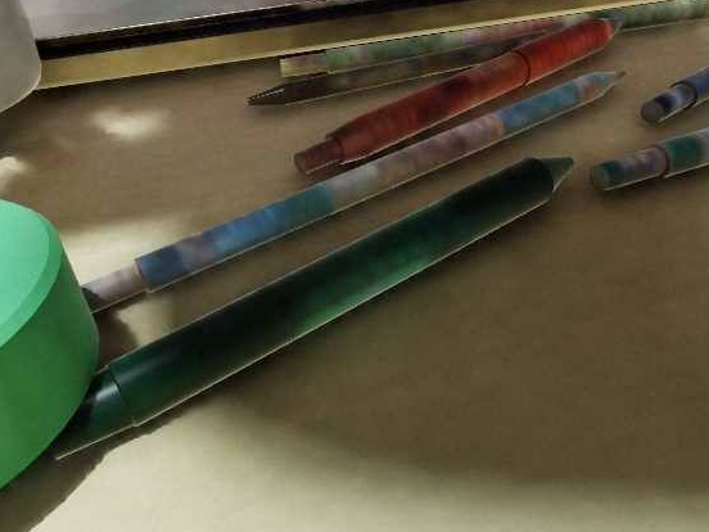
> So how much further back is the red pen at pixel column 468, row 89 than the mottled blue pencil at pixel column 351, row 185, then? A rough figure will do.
4 cm.
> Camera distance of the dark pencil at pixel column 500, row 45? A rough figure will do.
23 cm.
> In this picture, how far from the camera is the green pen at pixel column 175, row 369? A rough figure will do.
10 cm.
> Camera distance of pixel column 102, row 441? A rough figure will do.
10 cm.
